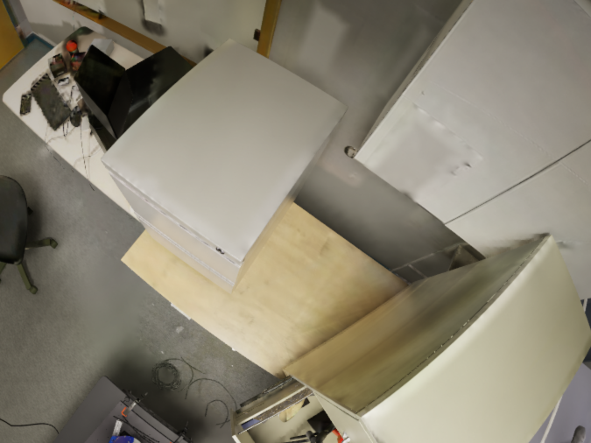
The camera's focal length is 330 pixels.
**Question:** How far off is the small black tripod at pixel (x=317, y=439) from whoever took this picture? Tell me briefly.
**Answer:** I'd say 81.4 cm.

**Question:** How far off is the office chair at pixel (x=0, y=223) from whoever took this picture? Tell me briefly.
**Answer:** I'd say 143.3 cm.

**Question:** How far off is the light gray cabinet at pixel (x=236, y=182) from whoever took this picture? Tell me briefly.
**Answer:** I'd say 66.3 cm.

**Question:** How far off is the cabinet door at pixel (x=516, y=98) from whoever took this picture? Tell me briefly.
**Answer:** I'd say 53.4 cm.

